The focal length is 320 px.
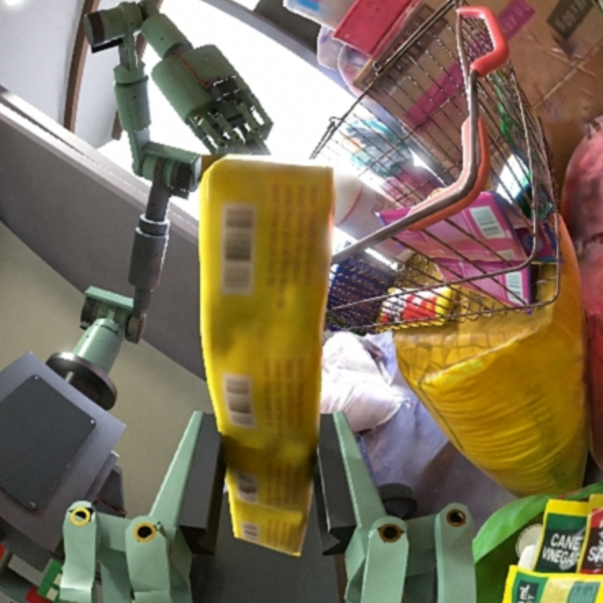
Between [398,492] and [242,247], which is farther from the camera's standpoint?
[398,492]

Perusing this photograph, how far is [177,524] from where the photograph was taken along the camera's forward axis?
0.224 feet

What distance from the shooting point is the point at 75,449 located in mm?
350

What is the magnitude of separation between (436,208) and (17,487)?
50.2 cm

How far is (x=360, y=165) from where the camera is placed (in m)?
0.755

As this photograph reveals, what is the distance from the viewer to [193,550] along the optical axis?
7.5cm

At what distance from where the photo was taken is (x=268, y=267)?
7.9cm

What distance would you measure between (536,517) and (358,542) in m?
0.481

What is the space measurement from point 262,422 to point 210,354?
2.8 cm

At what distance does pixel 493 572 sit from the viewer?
0.941 feet

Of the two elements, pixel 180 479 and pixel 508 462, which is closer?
pixel 180 479

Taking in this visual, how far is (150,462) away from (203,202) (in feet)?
6.308

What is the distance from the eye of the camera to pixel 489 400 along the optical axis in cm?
29.1

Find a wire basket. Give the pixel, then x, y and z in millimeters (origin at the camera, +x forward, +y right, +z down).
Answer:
[463, 191], at (118, 69, -45)

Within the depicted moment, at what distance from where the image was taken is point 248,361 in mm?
88

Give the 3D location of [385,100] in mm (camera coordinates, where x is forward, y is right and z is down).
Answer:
(389, 128, -286)

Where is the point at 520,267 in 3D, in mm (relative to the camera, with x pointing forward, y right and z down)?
(169, 138, -20)

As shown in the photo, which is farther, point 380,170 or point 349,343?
point 349,343
